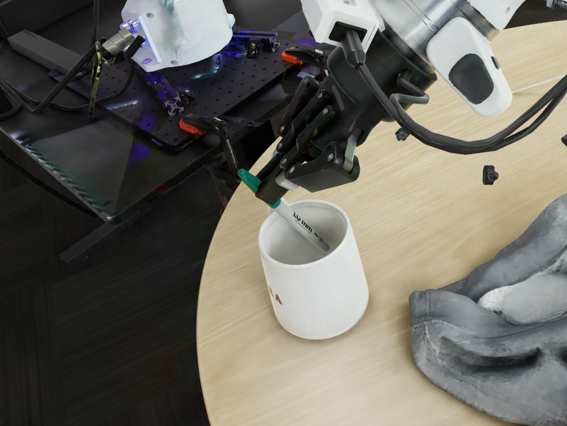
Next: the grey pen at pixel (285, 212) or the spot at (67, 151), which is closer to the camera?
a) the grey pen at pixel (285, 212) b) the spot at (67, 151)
a)
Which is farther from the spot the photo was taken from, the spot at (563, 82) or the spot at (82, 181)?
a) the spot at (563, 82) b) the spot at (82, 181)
b)
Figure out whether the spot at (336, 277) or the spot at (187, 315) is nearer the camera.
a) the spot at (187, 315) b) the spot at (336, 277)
b)
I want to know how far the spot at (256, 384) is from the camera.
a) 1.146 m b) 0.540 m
b)
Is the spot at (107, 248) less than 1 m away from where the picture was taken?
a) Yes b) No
b)
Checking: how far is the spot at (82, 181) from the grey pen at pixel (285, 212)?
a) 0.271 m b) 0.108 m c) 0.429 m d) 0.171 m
c)
